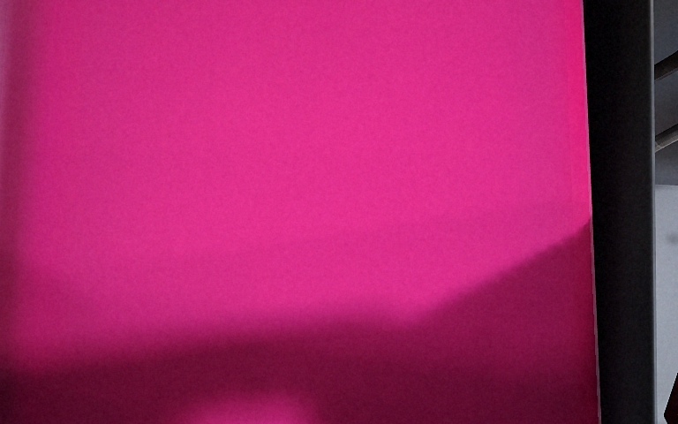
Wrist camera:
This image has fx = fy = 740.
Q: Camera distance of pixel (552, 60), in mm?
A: around 88 millimeters
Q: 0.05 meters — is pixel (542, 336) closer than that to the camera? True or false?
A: false
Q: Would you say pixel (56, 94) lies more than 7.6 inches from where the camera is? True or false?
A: false
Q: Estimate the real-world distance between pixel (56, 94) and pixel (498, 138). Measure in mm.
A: around 52 millimeters
